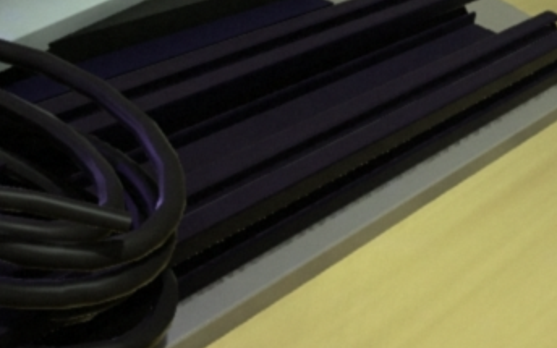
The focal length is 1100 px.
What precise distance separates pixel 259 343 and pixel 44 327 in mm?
80

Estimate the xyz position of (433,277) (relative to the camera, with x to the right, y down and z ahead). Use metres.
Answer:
(0.055, 0.036, 0.390)

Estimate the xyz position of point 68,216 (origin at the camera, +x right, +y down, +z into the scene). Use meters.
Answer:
(-0.050, 0.010, 0.265)

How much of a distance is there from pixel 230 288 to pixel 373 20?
7.37 inches

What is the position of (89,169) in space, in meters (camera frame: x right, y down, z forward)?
(-0.054, -0.001, 0.318)

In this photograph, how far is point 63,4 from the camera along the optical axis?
40.4 centimetres

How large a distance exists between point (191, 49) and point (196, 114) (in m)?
0.028

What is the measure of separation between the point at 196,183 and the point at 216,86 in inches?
2.85

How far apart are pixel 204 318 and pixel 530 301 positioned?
122 millimetres

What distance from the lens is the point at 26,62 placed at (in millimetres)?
340

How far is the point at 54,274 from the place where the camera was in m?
0.309

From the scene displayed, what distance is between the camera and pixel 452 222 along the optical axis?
0.424m

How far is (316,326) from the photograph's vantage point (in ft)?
1.170

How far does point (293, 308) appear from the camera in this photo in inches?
14.29

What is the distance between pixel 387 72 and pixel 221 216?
188 millimetres

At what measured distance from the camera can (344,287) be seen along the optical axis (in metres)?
0.377

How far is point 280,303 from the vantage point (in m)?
0.364

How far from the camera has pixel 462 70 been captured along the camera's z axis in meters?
0.475
